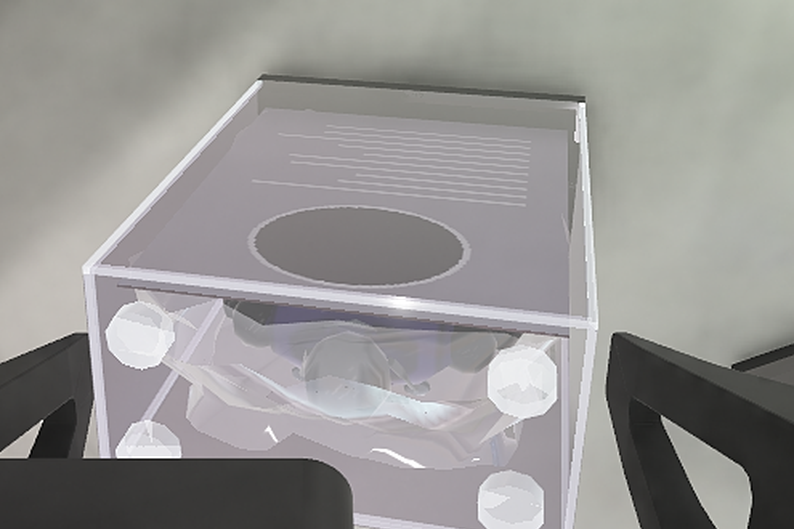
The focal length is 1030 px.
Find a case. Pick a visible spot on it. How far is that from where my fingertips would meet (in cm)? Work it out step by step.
Where the fingertips would meet: at (350, 362), depth ≈ 20.2 cm
Case: at (413, 222), depth ≈ 19.1 cm
Forward = object depth − fingertip depth = 19.1 − 20.2 = -1.1 cm
Right of the fingertips ≈ 1.1 cm
Down from the fingertips ≈ -2.8 cm
Distance = √(forward² + right² + down²) = √((-1.1)² + 1.1² + (-2.8)²) = 3.2 cm
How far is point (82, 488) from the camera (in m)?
0.12
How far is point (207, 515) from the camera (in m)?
0.11
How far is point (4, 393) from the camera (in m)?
0.15
